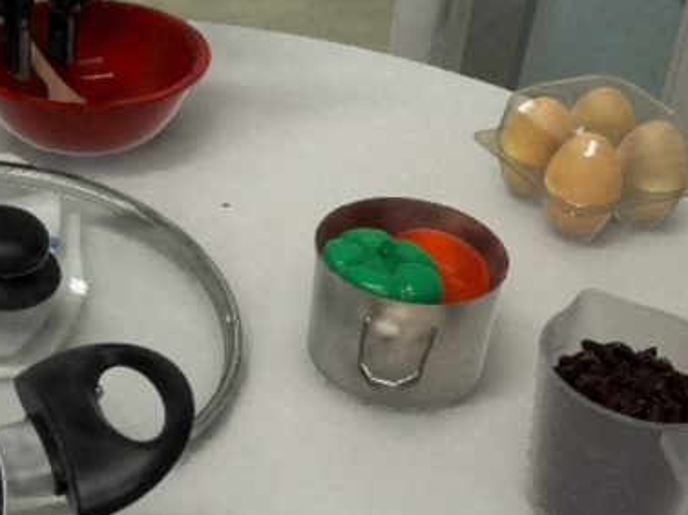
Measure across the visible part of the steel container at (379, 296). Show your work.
True size: about 8.8 cm
Edges: (312, 280), (492, 325)
Apparent size = sqrt((492 - 312)^2 + (325 - 280)^2) = 186 px
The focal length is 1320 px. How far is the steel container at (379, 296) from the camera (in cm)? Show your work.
Depth = focal length * true size / apparent size = 1320 * 8.8 / 186 = 62.5 cm
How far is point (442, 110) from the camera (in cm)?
91.6
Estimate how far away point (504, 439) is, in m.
0.62
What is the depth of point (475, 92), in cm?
94.3
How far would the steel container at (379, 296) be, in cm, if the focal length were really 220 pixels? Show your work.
Depth = focal length * true size / apparent size = 220 * 8.8 / 186 = 10.4 cm
